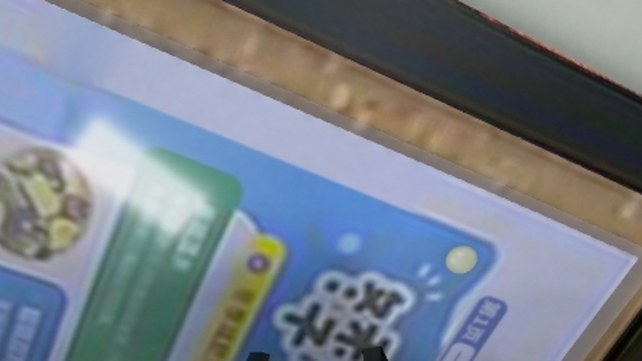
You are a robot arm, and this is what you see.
- If I'm looking through this camera, how far away is pixel <224, 111> in cm? Digits only.
= 14.9
- Next: depth of pixel <528, 341> minus depth of the cork board at <524, 127>. I need it in cm. Digits only.
= 3.4
- Pixel <372, 123> and pixel <580, 334>: how much farther off is the second one in cm? Digits only.
= 3.4
